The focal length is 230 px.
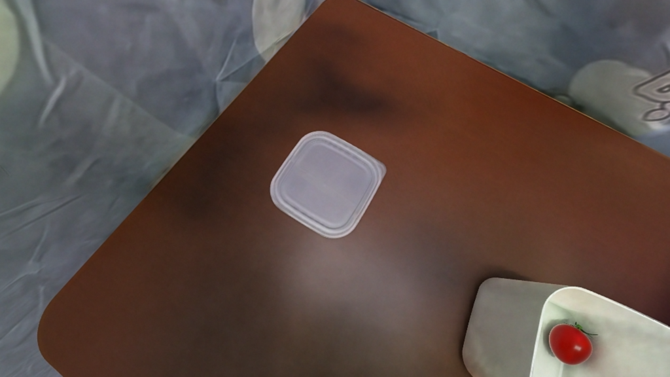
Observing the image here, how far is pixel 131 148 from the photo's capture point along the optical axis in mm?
257

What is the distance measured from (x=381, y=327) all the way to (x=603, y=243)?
286 mm

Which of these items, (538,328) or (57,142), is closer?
(538,328)

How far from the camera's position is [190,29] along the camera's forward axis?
26.6cm

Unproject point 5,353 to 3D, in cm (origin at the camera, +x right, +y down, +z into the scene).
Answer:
(-43.1, 21.6, 30.7)

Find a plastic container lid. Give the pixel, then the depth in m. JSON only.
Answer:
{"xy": [313, 186], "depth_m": 0.289}

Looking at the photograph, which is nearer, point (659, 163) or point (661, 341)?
point (661, 341)

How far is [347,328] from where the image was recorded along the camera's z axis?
0.251 meters

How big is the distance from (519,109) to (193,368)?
50.4 centimetres

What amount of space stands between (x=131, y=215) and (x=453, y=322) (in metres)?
0.387

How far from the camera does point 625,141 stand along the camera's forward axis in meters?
0.317

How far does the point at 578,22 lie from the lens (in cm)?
29.1

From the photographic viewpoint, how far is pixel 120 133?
0.238 metres

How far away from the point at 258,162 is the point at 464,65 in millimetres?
327

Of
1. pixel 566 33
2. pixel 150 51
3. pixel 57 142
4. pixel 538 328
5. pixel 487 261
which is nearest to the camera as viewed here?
pixel 538 328

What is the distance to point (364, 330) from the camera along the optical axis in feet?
0.822

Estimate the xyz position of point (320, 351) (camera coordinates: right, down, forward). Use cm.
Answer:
(-1.5, 17.0, 24.4)

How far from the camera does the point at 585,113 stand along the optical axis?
36.3 cm
